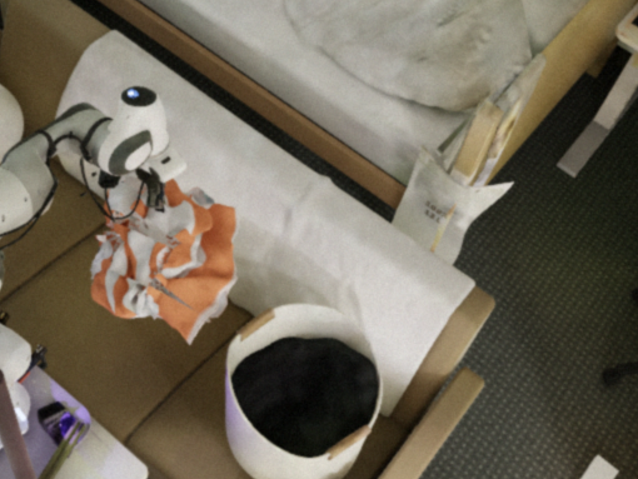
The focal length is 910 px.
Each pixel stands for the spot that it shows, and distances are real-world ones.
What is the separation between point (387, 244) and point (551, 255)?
131.4 centimetres

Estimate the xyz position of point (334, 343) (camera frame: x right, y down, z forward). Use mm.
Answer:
(42, 276, 2416)

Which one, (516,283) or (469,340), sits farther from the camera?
(516,283)

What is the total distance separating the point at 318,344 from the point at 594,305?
4.786 feet

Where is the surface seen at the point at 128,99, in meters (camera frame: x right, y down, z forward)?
(-0.372, -0.273, 1.777)

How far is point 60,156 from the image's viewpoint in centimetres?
290.6

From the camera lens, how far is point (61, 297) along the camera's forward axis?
2676mm

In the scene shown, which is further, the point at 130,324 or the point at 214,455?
the point at 130,324

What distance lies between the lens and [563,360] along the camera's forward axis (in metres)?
3.27

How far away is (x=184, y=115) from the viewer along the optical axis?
2.58m

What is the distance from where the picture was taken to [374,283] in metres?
2.42

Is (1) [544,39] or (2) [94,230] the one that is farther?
(1) [544,39]

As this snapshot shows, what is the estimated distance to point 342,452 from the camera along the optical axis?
86.46 inches

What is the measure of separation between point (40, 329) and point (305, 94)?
1.14 meters

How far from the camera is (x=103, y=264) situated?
2.20m

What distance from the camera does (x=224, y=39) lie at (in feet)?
10.27

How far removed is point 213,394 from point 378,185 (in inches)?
36.48
